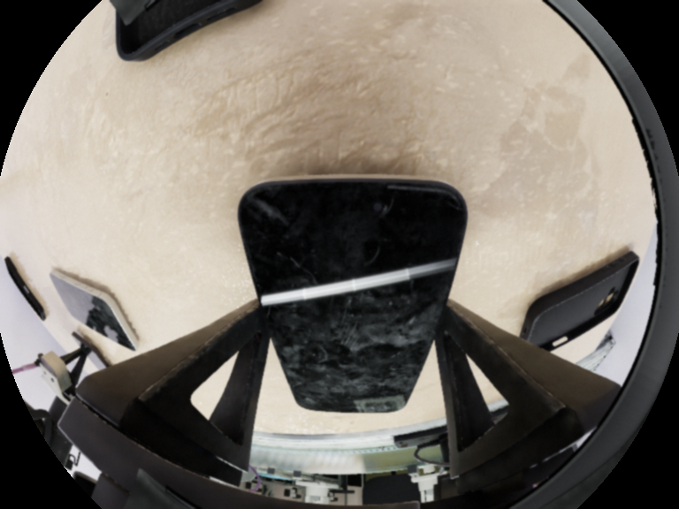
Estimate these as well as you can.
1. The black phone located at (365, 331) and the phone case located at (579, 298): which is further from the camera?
The phone case
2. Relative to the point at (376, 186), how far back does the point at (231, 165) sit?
26 mm
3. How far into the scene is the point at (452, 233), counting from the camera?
67 mm
